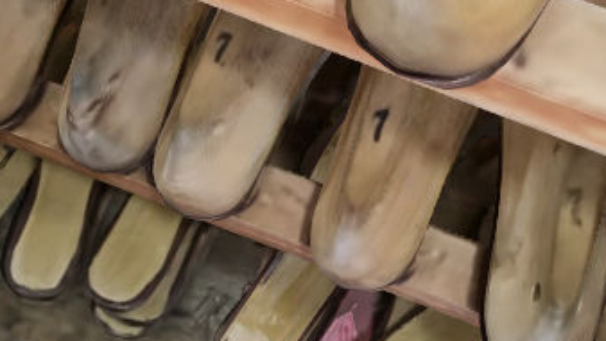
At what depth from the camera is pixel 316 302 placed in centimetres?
73.2

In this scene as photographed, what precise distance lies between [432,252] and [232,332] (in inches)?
9.01

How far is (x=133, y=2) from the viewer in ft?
1.684

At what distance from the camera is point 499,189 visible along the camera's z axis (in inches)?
21.86

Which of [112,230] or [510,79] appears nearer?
[510,79]

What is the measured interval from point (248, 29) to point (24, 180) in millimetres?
349

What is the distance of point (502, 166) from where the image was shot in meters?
0.549

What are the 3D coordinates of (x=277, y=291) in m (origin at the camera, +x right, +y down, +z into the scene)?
(-0.019, 0.087, 0.735)

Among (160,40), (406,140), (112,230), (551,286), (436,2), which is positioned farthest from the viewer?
(112,230)

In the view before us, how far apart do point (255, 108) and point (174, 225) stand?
26.6cm

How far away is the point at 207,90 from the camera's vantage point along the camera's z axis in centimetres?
48.7

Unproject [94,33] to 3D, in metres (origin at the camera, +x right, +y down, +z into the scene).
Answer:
(-0.101, -0.066, 0.497)

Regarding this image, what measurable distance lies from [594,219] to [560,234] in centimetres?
1.7

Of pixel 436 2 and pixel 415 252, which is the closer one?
pixel 436 2

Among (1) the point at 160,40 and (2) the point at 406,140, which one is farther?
(1) the point at 160,40

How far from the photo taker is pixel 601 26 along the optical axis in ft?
1.028

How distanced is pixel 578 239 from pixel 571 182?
0.027 meters

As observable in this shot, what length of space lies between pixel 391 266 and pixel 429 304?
0.201 feet

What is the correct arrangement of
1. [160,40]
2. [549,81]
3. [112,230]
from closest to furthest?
[549,81] → [160,40] → [112,230]

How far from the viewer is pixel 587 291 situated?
0.483 m

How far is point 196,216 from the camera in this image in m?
0.533

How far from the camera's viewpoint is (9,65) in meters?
0.536

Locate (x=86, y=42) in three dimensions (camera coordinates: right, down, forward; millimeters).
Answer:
(-104, -62, 495)
